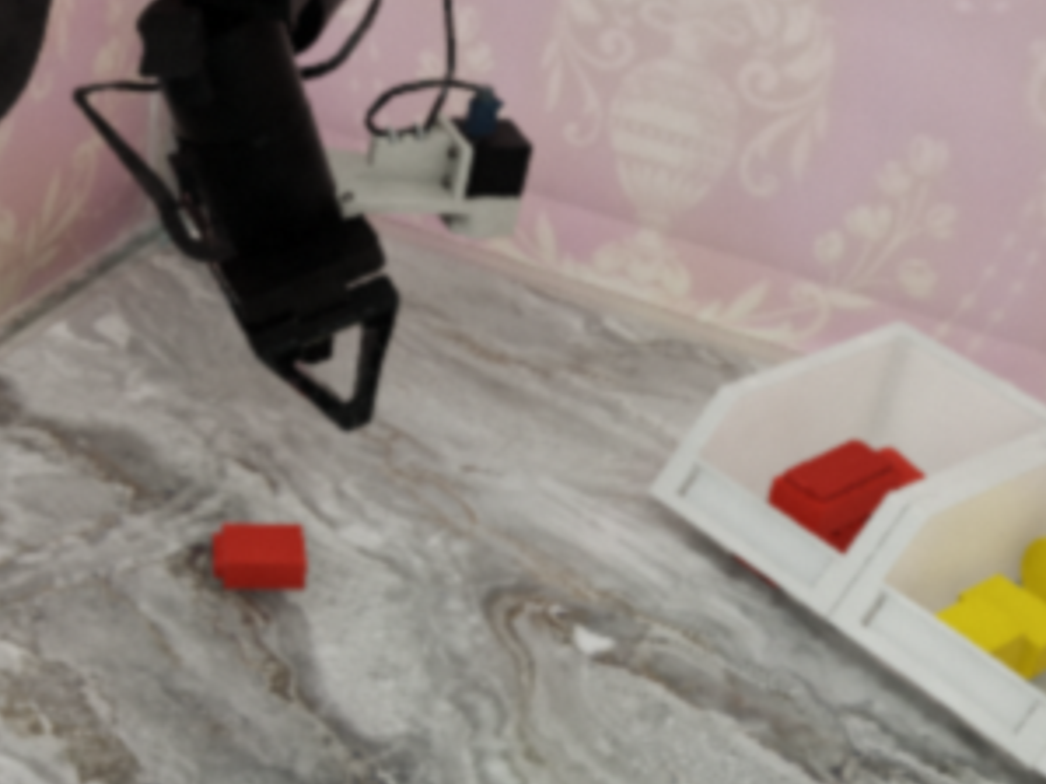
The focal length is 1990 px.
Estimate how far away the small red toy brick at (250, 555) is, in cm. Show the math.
Physical size ≈ 4.4 cm
Endpoints: (213, 554), (307, 558)
Size in the image = √((307 − 213)² + (558 − 554)²) = 94 px
Distance = focal length × physical size ÷ size in the image = 1990 × 4.4 ÷ 94 = 93.1 cm
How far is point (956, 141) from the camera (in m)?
1.11
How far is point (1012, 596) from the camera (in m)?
0.96
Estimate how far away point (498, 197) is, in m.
0.88
